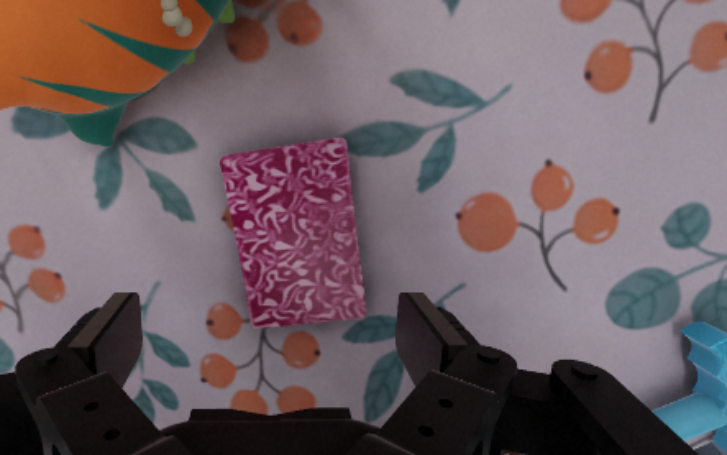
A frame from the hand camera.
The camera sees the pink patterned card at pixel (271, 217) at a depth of 200 mm.
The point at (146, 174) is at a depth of 193 mm.
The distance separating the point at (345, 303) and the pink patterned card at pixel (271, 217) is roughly 55 mm.
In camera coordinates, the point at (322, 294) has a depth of 212 mm.
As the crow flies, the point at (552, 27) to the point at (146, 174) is 193 mm.
